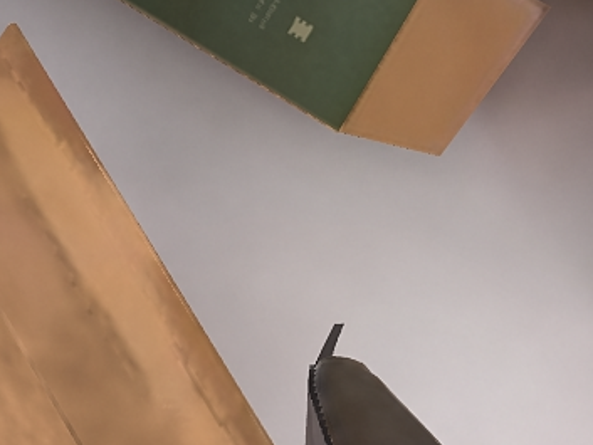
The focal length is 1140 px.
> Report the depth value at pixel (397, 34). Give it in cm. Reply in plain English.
Looks like 31.3 centimetres.
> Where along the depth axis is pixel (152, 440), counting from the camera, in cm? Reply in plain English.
About 9.4 centimetres from the camera.
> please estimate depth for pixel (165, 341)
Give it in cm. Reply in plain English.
It's 9.9 centimetres away.
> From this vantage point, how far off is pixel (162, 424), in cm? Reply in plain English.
About 9.5 centimetres.
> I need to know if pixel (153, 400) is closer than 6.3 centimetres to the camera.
Nope.
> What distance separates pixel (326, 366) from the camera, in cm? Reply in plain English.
About 8.5 centimetres.
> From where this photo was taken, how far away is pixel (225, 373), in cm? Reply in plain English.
The camera is 10.1 centimetres from pixel (225, 373).
